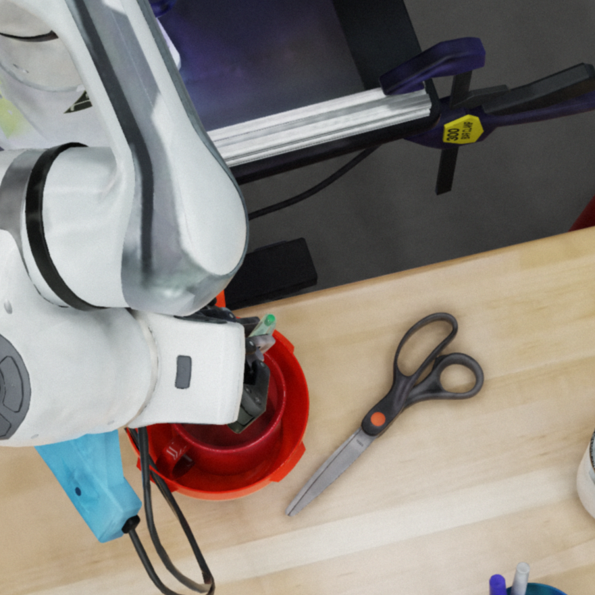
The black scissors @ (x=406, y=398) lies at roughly 1.88 m from the camera.
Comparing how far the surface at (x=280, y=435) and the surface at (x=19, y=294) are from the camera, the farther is the surface at (x=280, y=435).
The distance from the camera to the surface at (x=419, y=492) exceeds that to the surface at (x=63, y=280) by 0.41 m.
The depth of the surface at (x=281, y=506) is 1.86 m.
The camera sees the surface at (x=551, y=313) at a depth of 1.91 m.
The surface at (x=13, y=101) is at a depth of 1.91 m.
